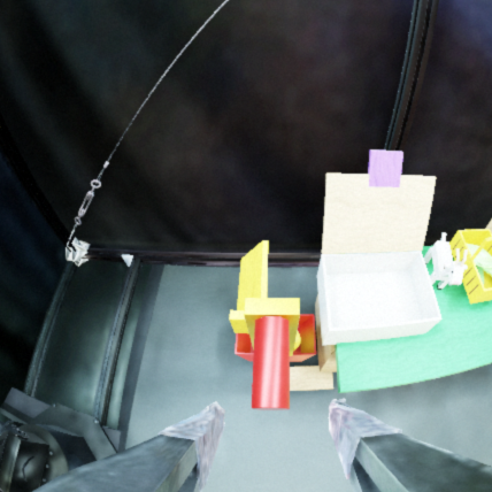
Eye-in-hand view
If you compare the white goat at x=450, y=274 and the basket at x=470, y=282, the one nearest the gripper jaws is the white goat.
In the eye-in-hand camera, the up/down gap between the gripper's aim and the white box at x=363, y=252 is 0.1 centimetres up.
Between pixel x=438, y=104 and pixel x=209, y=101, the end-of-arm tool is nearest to pixel x=209, y=101.
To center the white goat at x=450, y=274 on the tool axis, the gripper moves 19.5 centimetres right and 1.7 centimetres down.
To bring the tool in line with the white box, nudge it right.
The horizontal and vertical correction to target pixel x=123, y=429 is 23.2 centimetres left and 29.1 centimetres down.
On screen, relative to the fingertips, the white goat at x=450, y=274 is higher.
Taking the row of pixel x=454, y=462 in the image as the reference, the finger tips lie above it.
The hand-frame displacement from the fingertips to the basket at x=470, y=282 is 24.1 centimetres right, 3.6 centimetres down and 19.5 centimetres forward.
